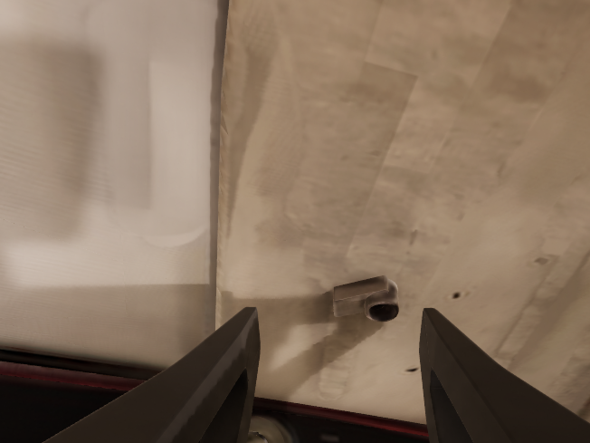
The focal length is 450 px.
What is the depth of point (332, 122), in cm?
8.9
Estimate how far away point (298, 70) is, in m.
0.082
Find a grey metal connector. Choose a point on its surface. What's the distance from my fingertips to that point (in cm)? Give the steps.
Where the fingertips would meet: at (340, 327), depth ≈ 11.5 cm
Grey metal connector: at (376, 295), depth ≈ 11.6 cm
Ahead = object depth - fingertip depth = 11.6 - 11.5 = 0.1 cm
Right of the fingertips ≈ 0.9 cm
Down from the fingertips ≈ -0.8 cm
Total distance = √(ahead² + right² + down²) = √(0.1² + 0.9² + (-0.8)²) = 1.2 cm
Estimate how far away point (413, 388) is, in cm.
15.8
